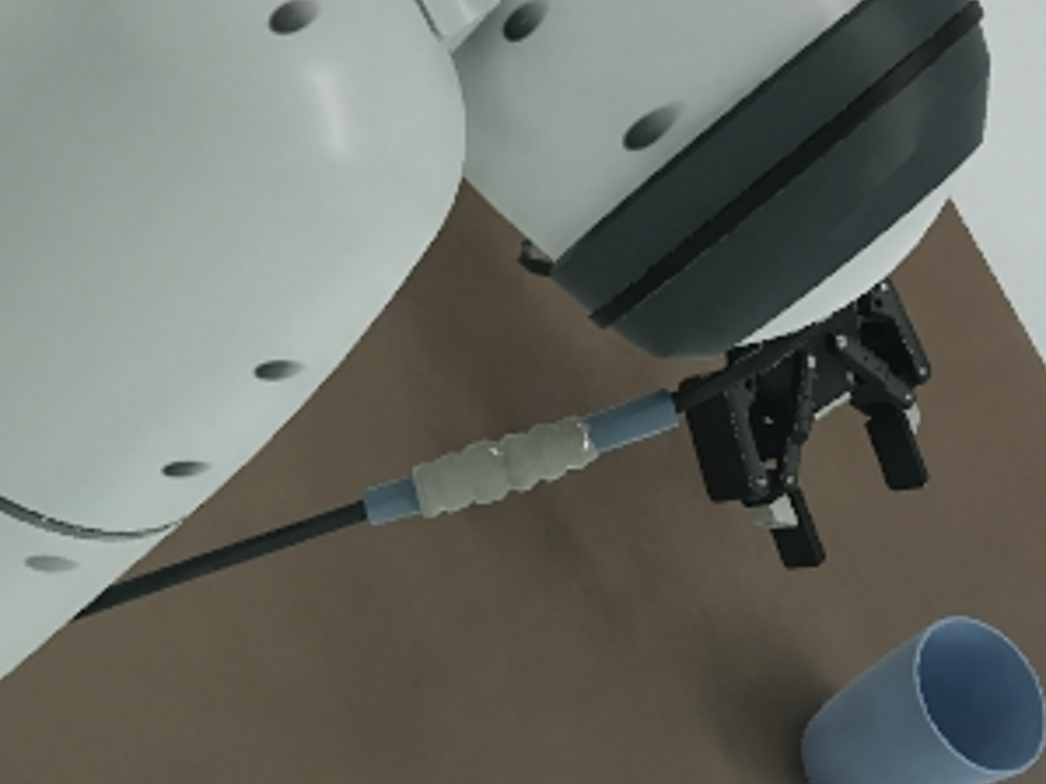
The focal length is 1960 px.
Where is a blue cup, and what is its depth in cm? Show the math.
Location: (914, 705)
Endpoints: (801, 756), (1035, 678)
Apparent size = sqrt((1035 - 801)^2 + (756 - 678)^2) = 247 px
Physical size: about 12.0 cm
Depth = focal length * physical size / apparent size = 1960 * 12.0 / 247 = 95.2 cm
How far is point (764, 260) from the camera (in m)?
0.386
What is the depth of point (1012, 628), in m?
1.104
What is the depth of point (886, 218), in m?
0.388
